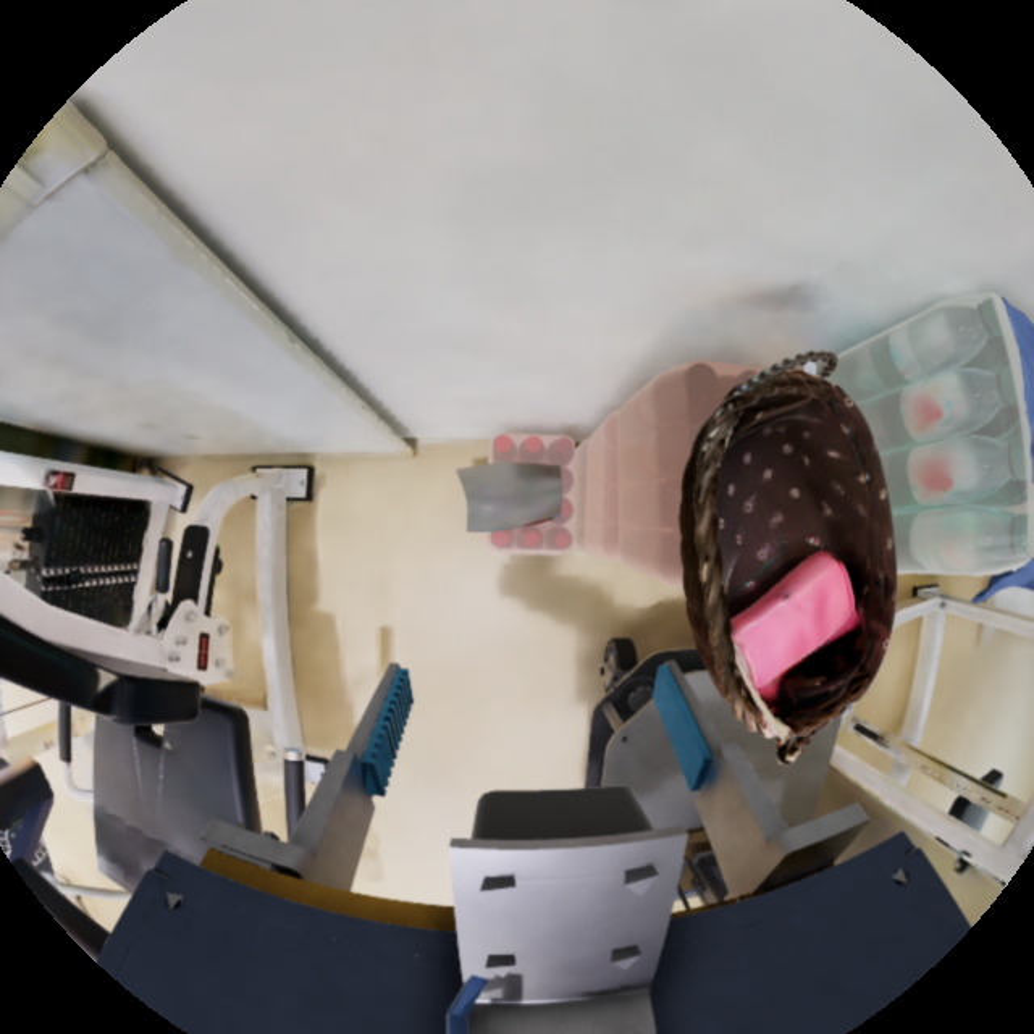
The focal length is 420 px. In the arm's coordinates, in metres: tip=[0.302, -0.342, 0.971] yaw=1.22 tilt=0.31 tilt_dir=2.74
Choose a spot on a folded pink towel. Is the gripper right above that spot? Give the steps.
Folded pink towel: pixel (824, 584)
Going straight down, the gripper lands at: (513, 552)
Error right in the picture ≈ 0.277 m
Error up in the picture ≈ 0.006 m, ignoring height (the point only appears below the landing spot because of the viewpoint)
Picture right, in the arm's axes = (cos(yaw), sin(yaw)) = (cos(1.22), sin(1.22)) = (0.344, 0.939)
Picture up, in the arm's axes = (-sin(yaw), cos(yaw)) = (-0.939, 0.344)
Move = error right × picture right + error up × picture up = 0.277 × (0.344, 0.939) + 0.006 × (-0.939, 0.344) = (0.090, 0.262) m
Goal = tip + move = (0.302, -0.342) + (0.090, 0.262) = (0.392, -0.080) m
Length of the move = √(0.090² + 0.262²) = 0.277 m
Lined up (within 0.02 m)? 0.277 ≥ 0.02, so no
